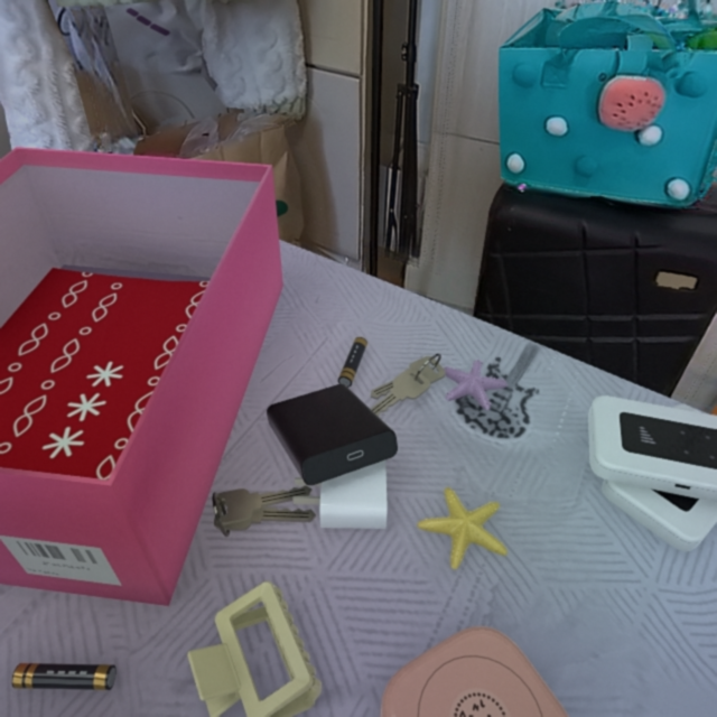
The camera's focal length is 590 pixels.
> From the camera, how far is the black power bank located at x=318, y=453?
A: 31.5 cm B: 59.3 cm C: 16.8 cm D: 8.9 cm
A: 31.5 cm
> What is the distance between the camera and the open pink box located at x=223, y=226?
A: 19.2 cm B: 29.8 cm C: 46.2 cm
C: 46.2 cm
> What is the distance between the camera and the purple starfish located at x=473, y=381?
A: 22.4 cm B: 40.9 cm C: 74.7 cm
B: 40.9 cm
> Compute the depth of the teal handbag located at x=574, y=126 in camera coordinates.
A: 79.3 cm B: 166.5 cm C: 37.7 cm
A: 79.3 cm
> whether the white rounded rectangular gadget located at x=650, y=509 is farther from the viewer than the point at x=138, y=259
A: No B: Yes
A: No
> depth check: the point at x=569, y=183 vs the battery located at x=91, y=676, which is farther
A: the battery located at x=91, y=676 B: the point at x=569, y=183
B: the point at x=569, y=183
